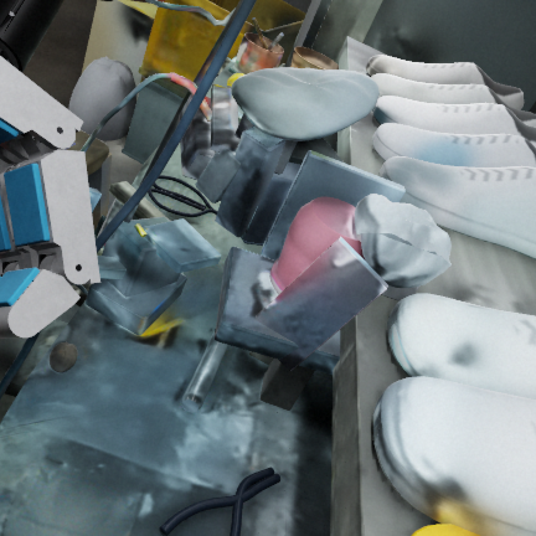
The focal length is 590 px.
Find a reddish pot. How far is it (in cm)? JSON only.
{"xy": [251, 51], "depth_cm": 132.3}
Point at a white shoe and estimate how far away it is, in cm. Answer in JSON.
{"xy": [496, 204], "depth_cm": 65.3}
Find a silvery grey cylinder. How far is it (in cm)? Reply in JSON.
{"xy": [195, 390], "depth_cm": 57.5}
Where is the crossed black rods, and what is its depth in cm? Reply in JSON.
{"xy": [243, 496], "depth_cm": 52.1}
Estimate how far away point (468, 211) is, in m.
0.650
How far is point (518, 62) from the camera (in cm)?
155.2
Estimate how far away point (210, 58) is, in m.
0.517
